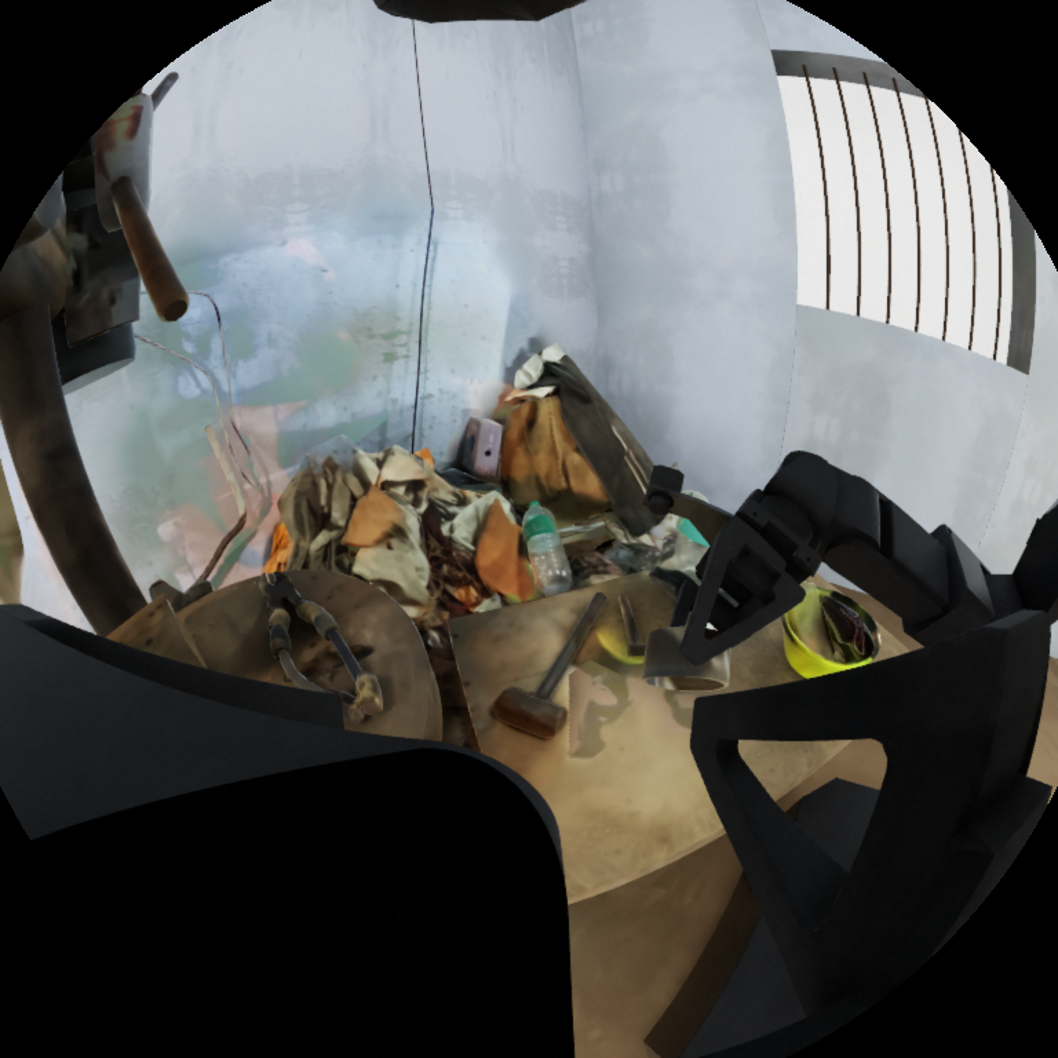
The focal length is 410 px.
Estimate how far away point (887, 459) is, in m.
0.970
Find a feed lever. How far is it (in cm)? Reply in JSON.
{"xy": [159, 281], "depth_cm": 8.3}
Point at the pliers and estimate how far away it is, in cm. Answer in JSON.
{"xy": [328, 626], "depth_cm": 29.2}
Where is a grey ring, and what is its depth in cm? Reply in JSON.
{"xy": [670, 674], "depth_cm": 20.8}
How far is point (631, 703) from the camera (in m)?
0.531
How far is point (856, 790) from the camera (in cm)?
43.8
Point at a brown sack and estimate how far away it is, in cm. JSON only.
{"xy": [555, 474], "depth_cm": 100.1}
